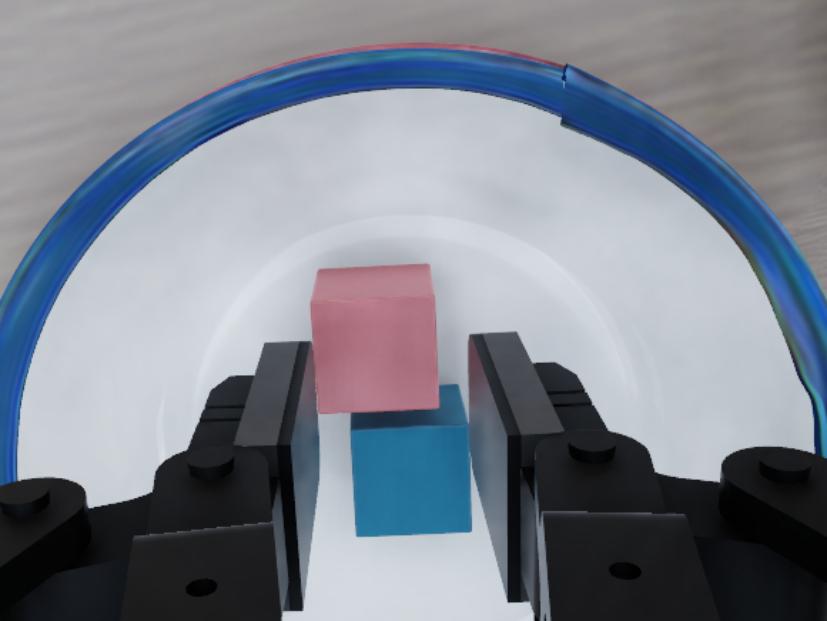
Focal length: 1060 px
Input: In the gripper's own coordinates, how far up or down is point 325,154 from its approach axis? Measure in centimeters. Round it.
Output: Shift 3 centimeters up.
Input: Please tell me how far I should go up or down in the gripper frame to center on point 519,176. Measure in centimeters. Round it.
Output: Move 3 centimeters up.
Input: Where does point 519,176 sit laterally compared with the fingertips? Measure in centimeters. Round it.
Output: 2 centimeters right to line up with point 519,176.
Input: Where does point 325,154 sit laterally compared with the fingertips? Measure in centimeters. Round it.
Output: 1 centimeter left to line up with point 325,154.
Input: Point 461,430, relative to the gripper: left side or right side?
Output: I'm going with right.
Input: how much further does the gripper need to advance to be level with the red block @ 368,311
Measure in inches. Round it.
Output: 1 inch more.
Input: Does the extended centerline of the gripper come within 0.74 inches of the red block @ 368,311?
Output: Yes
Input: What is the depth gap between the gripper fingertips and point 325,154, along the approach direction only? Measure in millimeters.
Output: Point 325,154 is 33 millimeters ahead.
